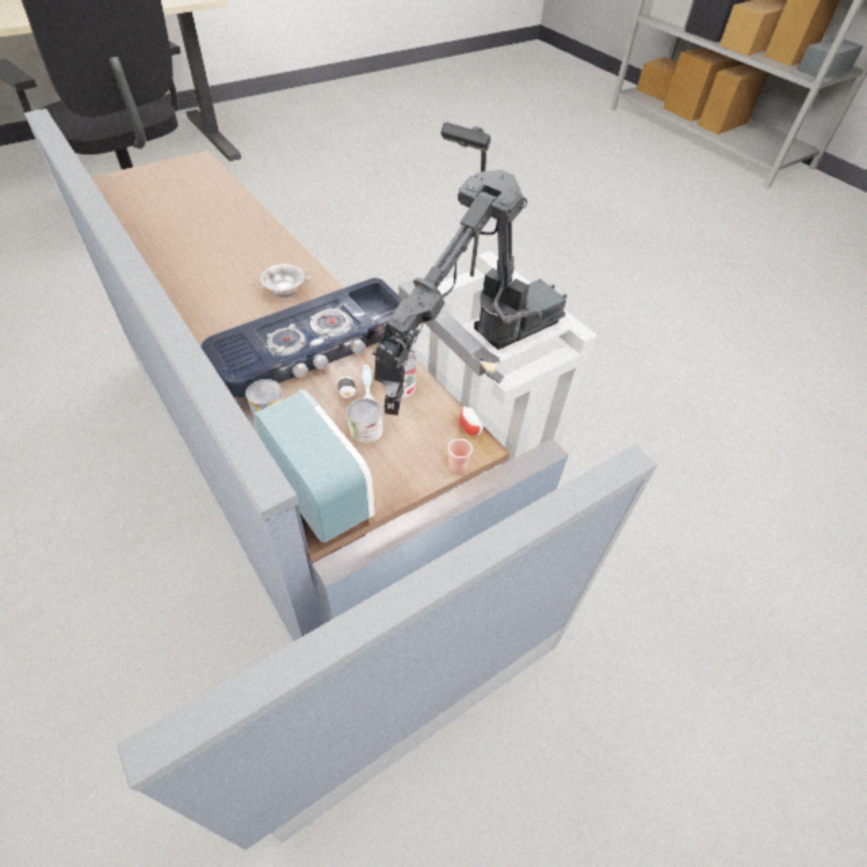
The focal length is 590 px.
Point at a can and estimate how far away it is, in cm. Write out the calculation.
Location: (373, 426)
Endpoints: (363, 398), (367, 442)
Size in the image = √((367 − 363)² + (442 − 398)²) = 44 px
True size ≈ 8.4 cm
Distance from the camera = focal length × true size ÷ size in the image = 590 × 8.4 ÷ 44 = 112.6 cm
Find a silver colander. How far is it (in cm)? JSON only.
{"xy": [287, 287], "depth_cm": 139.3}
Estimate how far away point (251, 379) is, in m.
1.150
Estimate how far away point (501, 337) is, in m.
1.270
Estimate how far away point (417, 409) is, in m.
1.173
